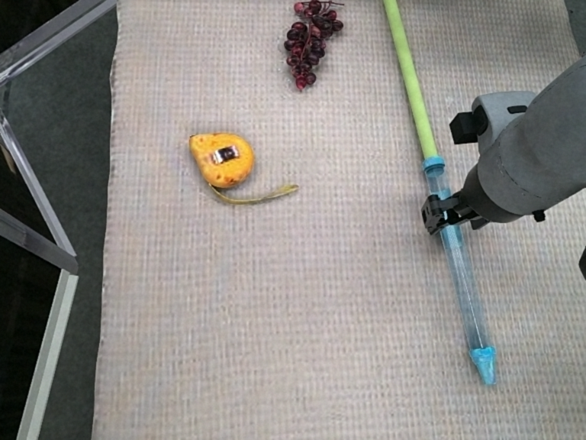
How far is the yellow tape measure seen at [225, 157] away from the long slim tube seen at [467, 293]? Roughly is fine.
36 centimetres

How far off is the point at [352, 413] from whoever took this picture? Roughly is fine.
59 centimetres

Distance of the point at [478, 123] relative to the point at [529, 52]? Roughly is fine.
39 centimetres

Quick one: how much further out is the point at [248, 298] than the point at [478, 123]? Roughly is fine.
13 centimetres

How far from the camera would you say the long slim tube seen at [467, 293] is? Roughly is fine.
61 centimetres

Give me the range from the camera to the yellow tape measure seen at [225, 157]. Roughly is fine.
63 centimetres

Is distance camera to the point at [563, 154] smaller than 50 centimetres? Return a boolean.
true

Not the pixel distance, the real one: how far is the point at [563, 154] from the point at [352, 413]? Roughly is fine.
39 centimetres

